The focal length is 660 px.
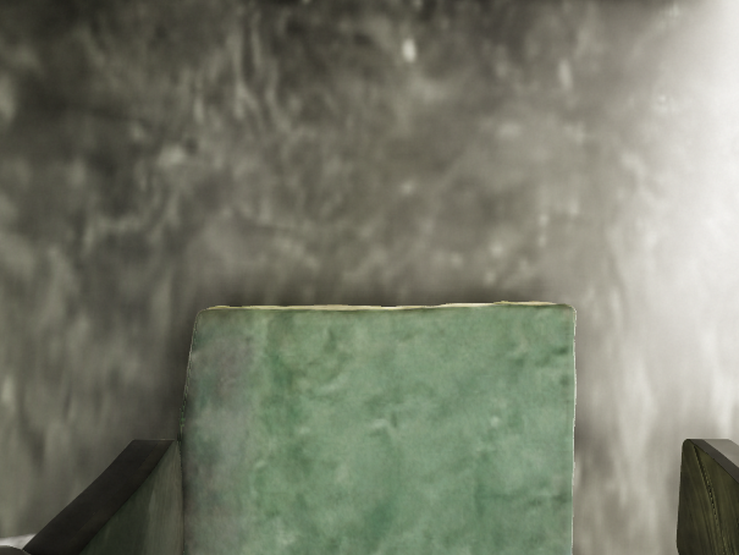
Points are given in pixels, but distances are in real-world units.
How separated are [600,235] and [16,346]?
0.124 m

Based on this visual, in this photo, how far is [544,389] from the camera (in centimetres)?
11.6

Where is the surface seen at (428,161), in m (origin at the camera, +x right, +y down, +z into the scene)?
(0.013, -0.024, 0.138)

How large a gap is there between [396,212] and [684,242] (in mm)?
61

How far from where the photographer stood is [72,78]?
0.141 meters

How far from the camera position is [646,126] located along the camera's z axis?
137 millimetres

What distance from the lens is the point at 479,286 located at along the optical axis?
0.136 m

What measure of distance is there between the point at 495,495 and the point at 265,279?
6.3cm

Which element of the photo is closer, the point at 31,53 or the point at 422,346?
the point at 422,346

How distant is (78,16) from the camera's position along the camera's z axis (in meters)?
0.142

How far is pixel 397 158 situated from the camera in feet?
0.454

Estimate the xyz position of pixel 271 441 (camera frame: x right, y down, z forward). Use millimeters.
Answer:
(-17, 29, 117)

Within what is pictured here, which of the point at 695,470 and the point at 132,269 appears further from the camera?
the point at 132,269

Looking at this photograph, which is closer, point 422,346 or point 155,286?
point 422,346

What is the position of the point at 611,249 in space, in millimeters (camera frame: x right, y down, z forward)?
(51, -6, 136)

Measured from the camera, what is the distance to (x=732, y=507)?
0.092 meters

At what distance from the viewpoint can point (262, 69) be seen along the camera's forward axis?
0.140m

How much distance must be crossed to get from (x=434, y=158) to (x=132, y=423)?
8.3 cm

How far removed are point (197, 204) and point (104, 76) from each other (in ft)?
0.109

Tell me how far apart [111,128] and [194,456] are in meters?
0.071

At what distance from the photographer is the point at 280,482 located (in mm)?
117
